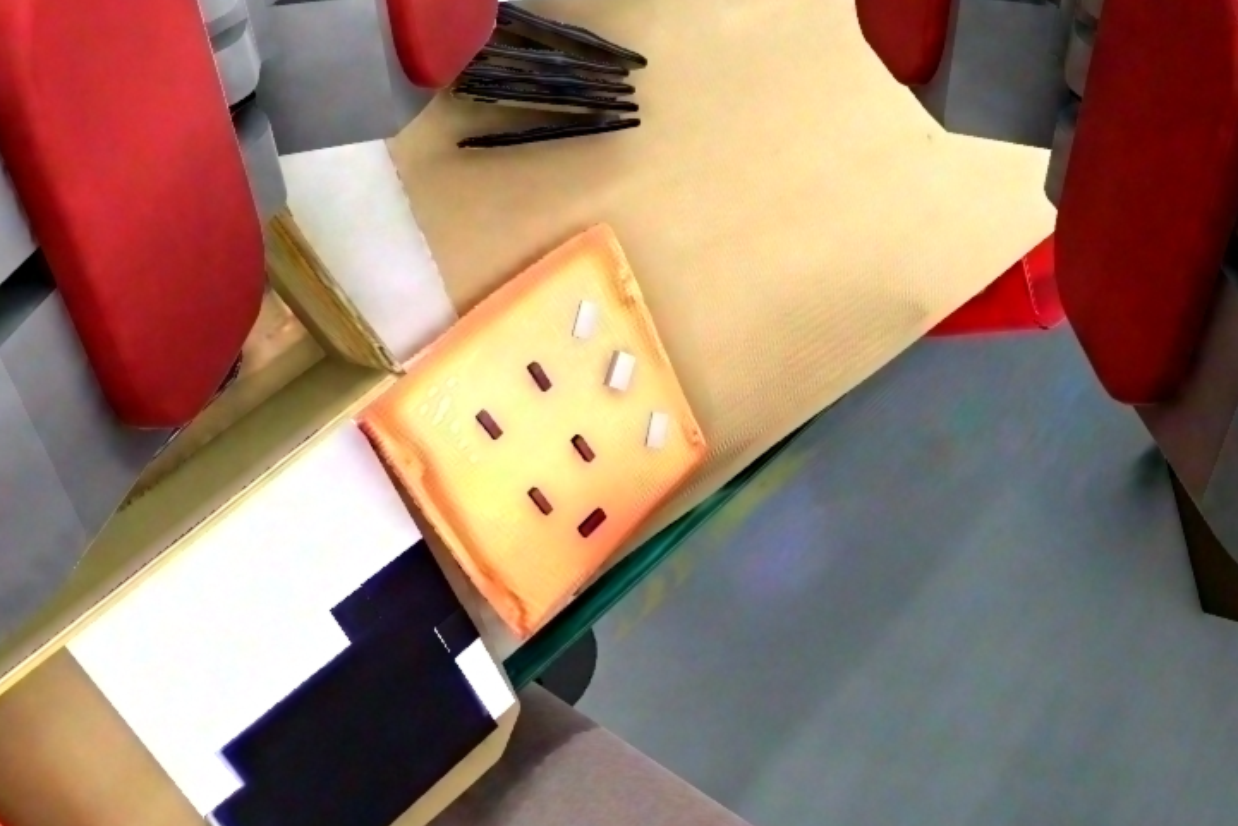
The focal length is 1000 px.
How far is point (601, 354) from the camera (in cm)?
51.2
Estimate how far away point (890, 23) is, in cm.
12.0
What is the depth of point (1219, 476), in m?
0.06
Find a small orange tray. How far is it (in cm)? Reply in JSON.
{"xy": [564, 481], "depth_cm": 49.9}
